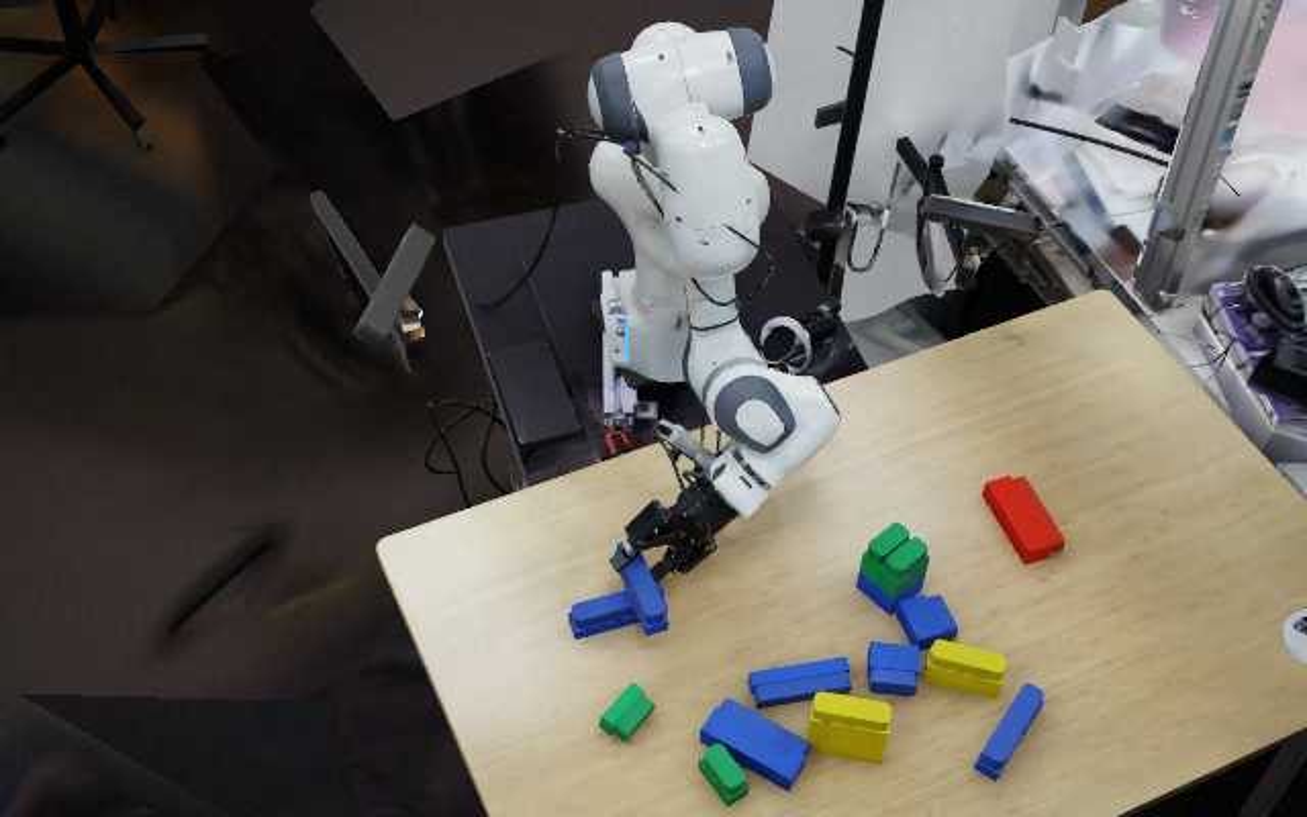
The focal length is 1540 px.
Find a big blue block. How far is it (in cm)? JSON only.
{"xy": [750, 734], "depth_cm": 188.5}
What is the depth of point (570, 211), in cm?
266.0
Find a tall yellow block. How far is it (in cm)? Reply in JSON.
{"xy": [832, 734], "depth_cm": 186.3}
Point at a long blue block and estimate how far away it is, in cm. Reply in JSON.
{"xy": [650, 615], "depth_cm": 194.3}
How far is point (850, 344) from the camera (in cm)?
247.7
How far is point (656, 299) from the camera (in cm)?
222.6
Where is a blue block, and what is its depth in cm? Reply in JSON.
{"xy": [926, 630], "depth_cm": 198.9}
